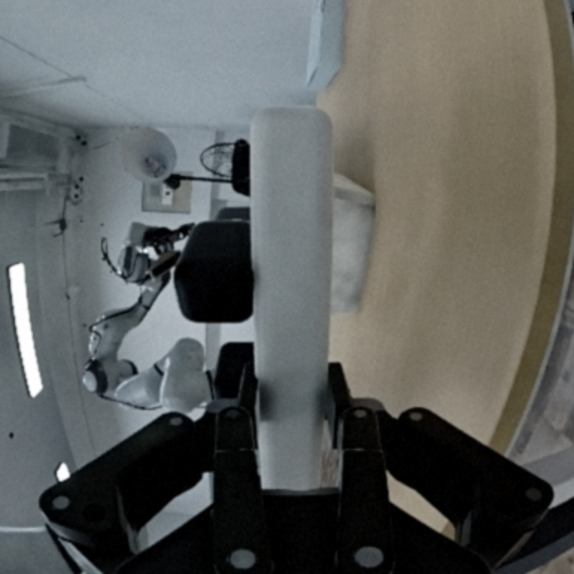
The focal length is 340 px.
The depth of pixel <434, 202> is 285 mm.
Pixel <434, 202> and pixel <272, 443> sit about 249 mm from each other.
A straight line from pixel <491, 430> to pixel <559, 140> would be 183 mm long.
Along the camera's viewing axis, pixel <272, 443> is 141 mm out.
The distance separating pixel <421, 546> and pixel <239, 73> is roughly 2013 mm.
The camera depth at pixel <559, 140> is 135 mm.
